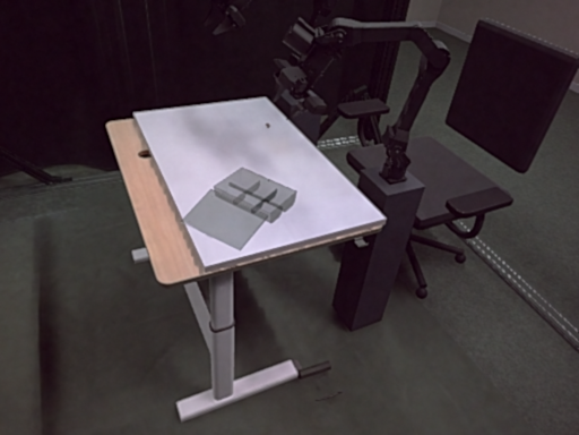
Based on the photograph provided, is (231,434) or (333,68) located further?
(333,68)

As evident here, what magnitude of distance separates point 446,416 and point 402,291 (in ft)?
1.73

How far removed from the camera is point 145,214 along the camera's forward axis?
1138 millimetres

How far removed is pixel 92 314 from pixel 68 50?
3.896ft

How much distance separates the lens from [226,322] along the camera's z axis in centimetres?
116.5

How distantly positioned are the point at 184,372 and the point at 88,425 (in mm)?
311

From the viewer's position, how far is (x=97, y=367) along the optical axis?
1463mm

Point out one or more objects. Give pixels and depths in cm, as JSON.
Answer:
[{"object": "clear divided plastic box", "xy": [236, 204], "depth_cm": 111.6}]

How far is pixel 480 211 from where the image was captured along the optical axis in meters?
1.36

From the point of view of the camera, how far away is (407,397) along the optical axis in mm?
1471

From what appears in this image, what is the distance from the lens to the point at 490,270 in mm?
1981

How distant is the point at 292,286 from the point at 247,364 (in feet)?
1.31

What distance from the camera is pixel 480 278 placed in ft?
6.35

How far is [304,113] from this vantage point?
68.60 inches

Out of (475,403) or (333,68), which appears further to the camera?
(333,68)

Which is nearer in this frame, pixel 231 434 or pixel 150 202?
pixel 150 202

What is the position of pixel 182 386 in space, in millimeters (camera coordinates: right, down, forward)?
(-344, 544, 1435)

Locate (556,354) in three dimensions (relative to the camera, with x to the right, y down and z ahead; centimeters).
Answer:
(99.4, 50.7, 165.6)
